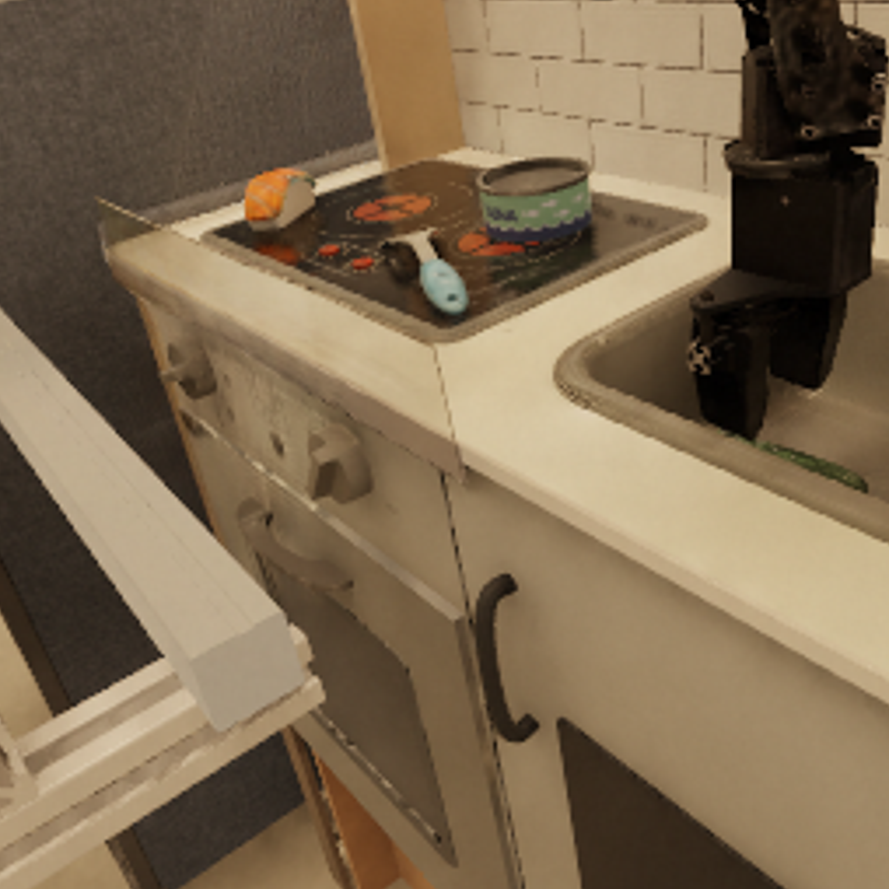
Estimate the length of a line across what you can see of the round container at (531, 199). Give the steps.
Actual span ≈ 6.2 cm
Opposite edges: (479, 199), (590, 199)
Apparent span = 590 - 479 = 111 px
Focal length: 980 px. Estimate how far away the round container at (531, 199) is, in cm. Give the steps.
Distance = focal length × actual span / apparent span = 980 × 6.2 / 111 = 54.7 cm
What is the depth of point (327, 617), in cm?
63.3
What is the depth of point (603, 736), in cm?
40.3
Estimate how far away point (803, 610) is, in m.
0.274
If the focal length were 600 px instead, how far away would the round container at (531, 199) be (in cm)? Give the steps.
Distance = focal length × actual span / apparent span = 600 × 6.2 / 111 = 33.5 cm
